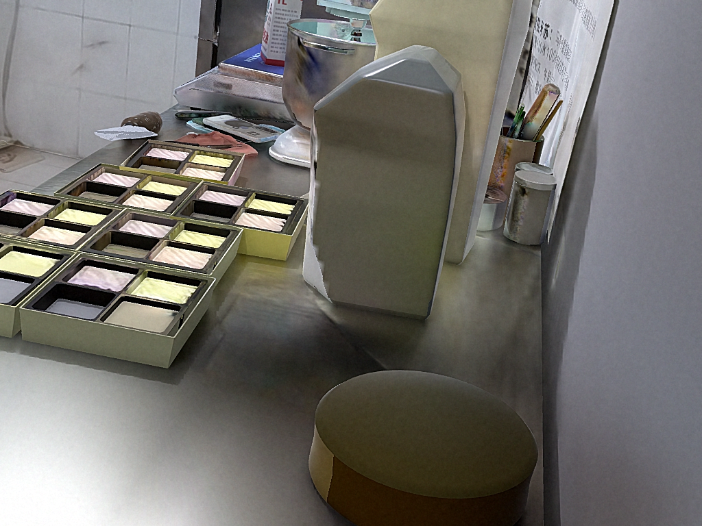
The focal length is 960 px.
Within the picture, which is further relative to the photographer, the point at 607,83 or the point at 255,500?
the point at 607,83

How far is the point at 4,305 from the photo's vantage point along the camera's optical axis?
41.61 inches

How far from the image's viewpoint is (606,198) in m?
1.109

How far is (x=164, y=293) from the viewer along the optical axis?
45.84 inches

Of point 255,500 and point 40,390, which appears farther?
point 40,390

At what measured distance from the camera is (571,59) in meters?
1.816

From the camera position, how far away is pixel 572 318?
120.1 centimetres

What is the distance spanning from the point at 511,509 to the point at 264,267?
1.977 feet

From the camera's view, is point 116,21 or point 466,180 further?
point 116,21

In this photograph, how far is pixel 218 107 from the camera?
2072 mm

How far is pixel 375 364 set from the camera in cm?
113.3

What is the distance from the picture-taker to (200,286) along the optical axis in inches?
46.41

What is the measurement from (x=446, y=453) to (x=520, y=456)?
72mm

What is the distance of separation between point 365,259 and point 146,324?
312 mm

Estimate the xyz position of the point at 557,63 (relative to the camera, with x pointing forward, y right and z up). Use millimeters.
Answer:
(2010, 434, 420)

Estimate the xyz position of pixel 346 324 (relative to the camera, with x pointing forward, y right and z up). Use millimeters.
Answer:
(1223, -6, -78)

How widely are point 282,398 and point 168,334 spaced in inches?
6.18
